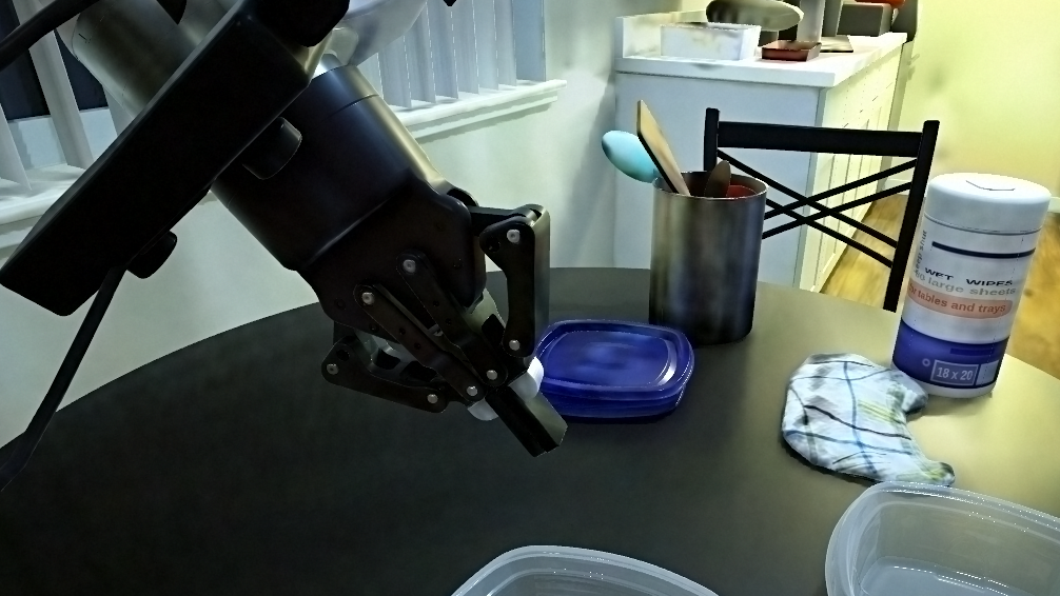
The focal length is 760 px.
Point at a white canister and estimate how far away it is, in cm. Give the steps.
Pixel: (953, 352)
Edge pixels: (944, 396), (980, 229)
Size in the image = sqrt((980 - 944)^2 + (396 - 229)^2) = 171 px
Physical size ≈ 17.4 cm
Distance from the camera = focal length * physical size / size in the image = 760 * 17.4 / 171 = 77.3 cm
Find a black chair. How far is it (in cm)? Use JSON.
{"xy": [849, 137], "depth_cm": 156.9}
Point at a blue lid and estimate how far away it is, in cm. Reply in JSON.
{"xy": [636, 358], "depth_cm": 79.2}
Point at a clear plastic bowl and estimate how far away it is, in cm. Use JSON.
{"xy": [1013, 584], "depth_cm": 53.5}
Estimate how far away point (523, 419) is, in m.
0.342
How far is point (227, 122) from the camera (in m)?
0.206
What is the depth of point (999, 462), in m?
0.685
